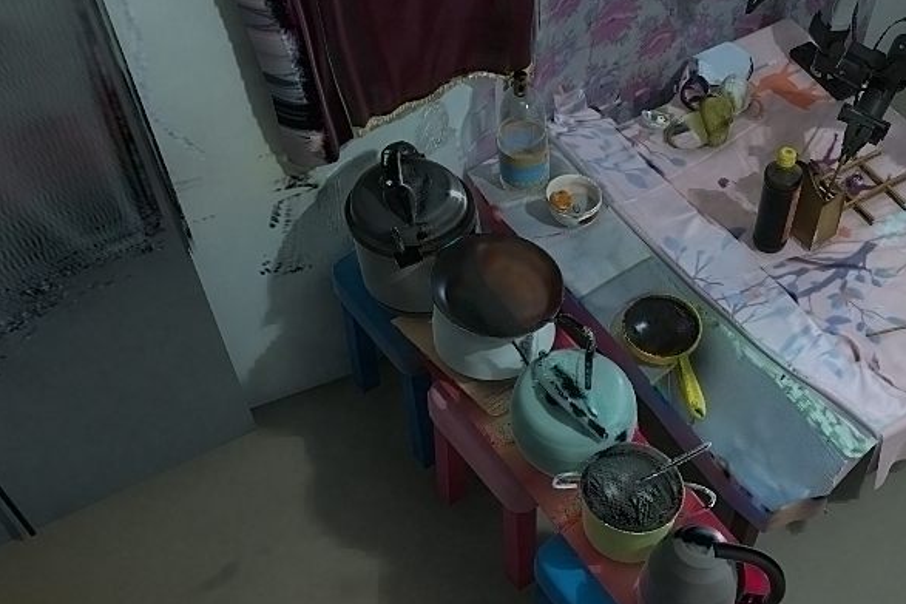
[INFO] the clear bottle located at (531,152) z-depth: 2.2 meters.
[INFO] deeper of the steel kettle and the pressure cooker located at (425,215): The pressure cooker.
